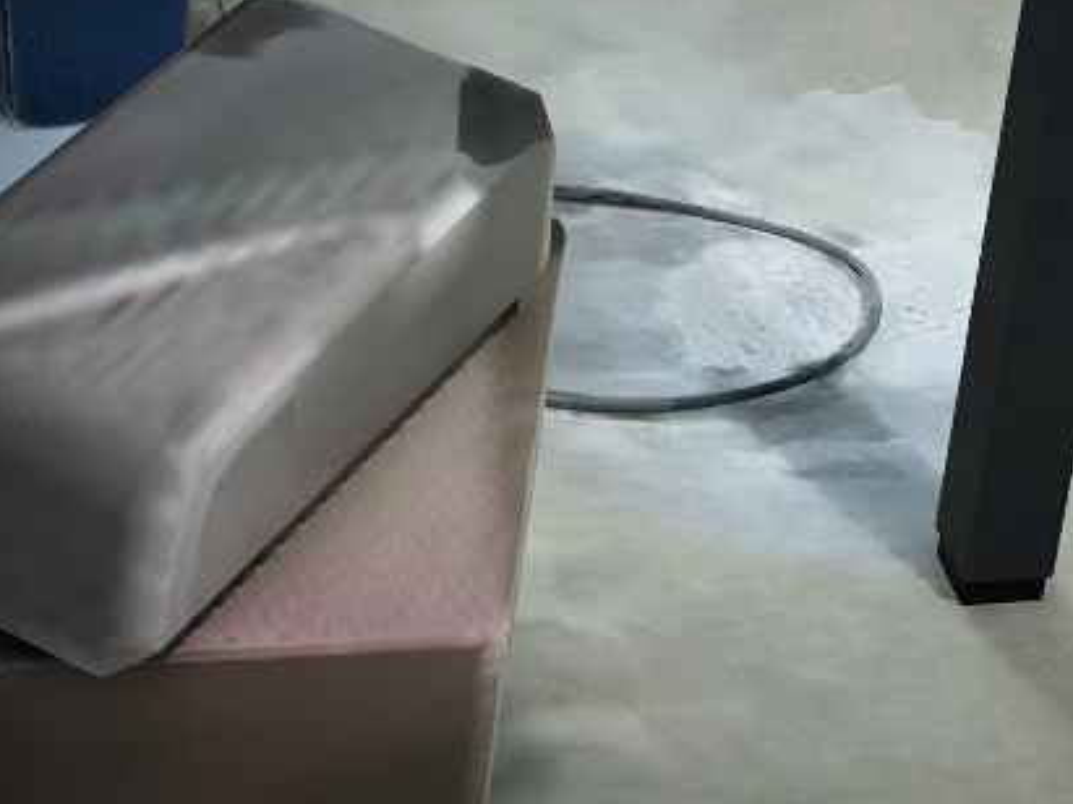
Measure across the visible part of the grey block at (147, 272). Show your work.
Real span ≈ 7.9 cm
Opposite edges: (40, 162), (341, 470)
Span in pixels = √((341 − 40)² + (470 − 162)²) = 431 px
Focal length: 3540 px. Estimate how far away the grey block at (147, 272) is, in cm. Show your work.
Depth = focal length × real span / span in pixels = 3540 × 7.9 / 431 = 64.9 cm
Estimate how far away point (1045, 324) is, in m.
1.96
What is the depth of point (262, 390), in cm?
61.6
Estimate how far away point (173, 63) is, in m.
0.68
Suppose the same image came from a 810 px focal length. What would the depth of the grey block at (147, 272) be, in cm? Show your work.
Depth = focal length × real span / span in pixels = 810 × 7.9 / 431 = 14.8 cm
